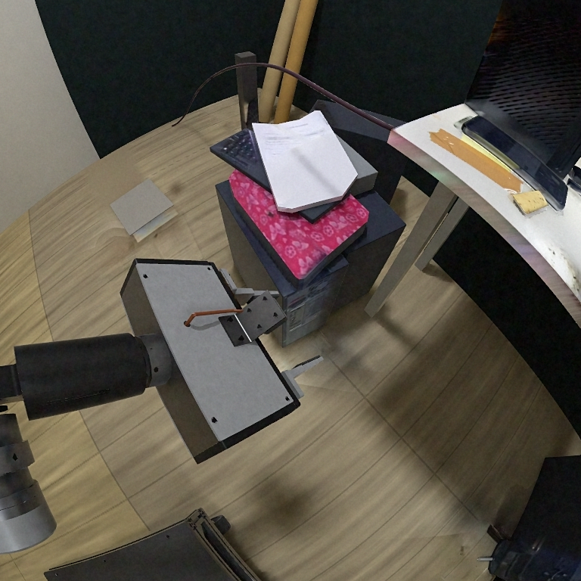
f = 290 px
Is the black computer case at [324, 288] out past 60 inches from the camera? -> No
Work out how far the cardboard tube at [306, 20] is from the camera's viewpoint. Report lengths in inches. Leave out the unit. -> 40.7
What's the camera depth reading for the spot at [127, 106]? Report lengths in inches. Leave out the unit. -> 53.8
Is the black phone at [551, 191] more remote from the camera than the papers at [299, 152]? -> No
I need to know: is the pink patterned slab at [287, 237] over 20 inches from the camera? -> Yes
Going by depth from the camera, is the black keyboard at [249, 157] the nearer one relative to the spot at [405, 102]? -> Yes
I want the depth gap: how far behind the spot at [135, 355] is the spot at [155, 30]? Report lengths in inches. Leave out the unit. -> 36.4
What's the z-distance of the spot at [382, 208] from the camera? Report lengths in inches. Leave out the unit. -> 30.2
